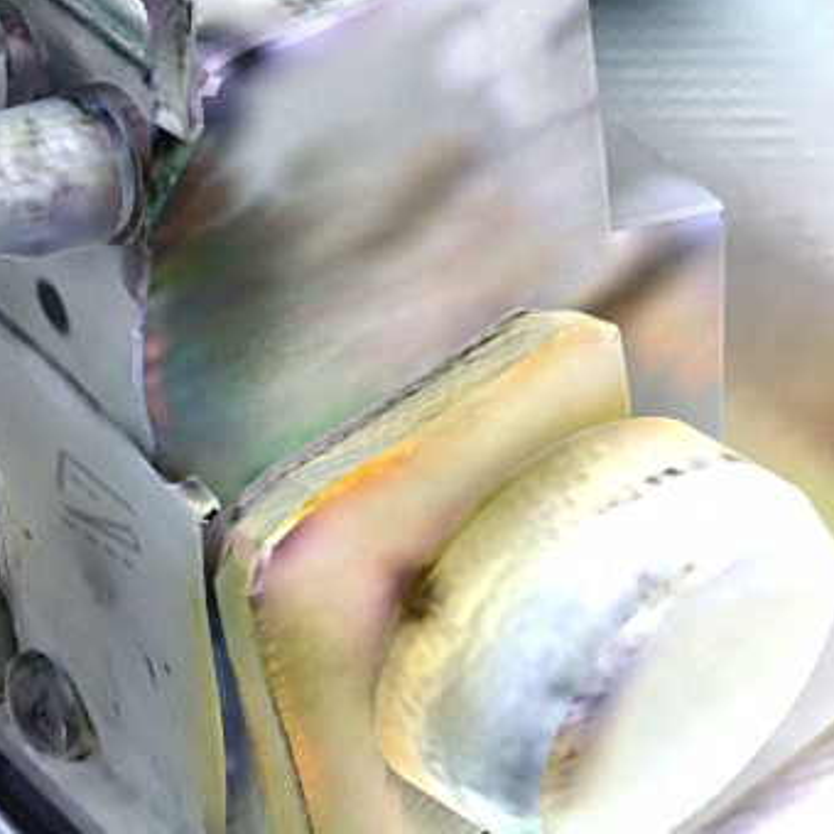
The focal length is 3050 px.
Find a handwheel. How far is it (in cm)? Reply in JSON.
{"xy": [587, 673], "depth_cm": 55.9}
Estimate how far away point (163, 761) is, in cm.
61.6
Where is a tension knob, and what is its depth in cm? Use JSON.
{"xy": [84, 192], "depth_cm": 51.2}
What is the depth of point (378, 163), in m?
0.547
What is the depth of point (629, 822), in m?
0.595
